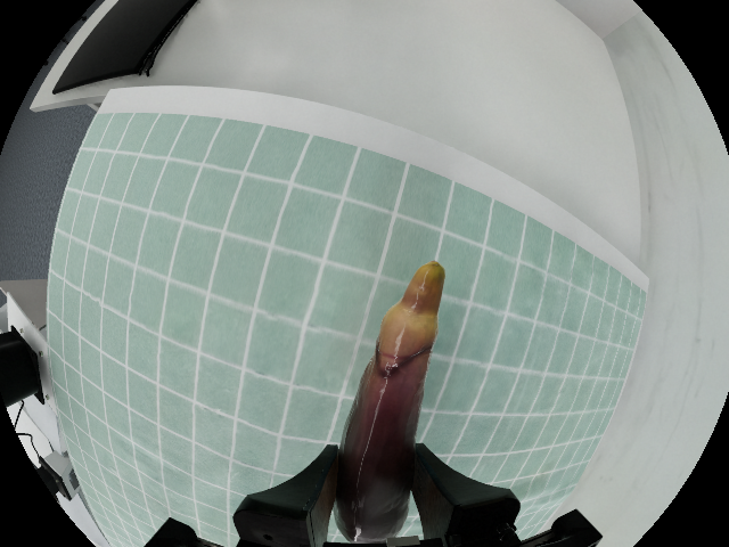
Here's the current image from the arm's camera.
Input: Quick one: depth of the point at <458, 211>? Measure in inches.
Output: 7.7 inches
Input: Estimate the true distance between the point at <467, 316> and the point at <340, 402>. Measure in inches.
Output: 4.7 inches
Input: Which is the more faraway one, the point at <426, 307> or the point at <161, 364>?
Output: the point at <161, 364>
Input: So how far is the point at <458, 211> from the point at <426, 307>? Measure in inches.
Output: 5.0 inches
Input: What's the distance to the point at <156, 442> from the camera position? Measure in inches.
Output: 6.4 inches
